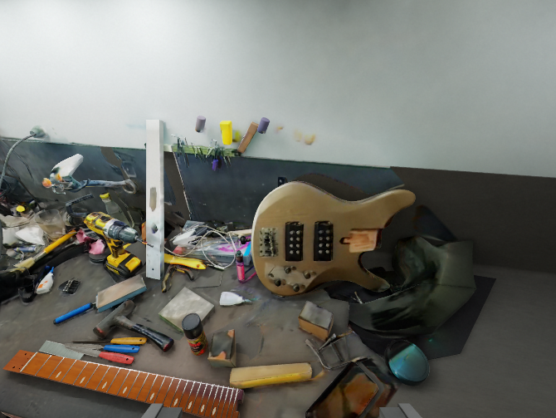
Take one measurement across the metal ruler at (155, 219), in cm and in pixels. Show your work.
Physical span ≈ 47.4 cm
Opposite edges: (155, 119), (155, 278)
Apparent span = 278 - 119 = 159 px
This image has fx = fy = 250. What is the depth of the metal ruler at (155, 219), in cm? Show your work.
Depth = focal length * physical span / apparent span = 250 * 47.4 / 159 = 74.5 cm
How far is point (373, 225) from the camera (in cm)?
67.3
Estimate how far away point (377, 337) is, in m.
0.621
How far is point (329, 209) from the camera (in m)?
0.677
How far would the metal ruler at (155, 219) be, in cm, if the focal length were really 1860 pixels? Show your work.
Depth = focal length * physical span / apparent span = 1860 * 47.4 / 159 = 554.5 cm
